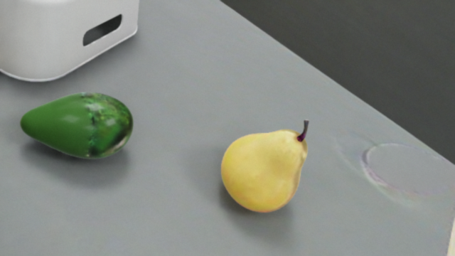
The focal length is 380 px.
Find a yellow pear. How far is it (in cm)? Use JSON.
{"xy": [274, 158], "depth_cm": 32.6}
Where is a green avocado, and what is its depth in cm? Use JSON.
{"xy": [65, 116], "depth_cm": 30.8}
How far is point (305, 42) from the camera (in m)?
1.353
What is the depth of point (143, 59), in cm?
48.1
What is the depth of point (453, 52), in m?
1.096
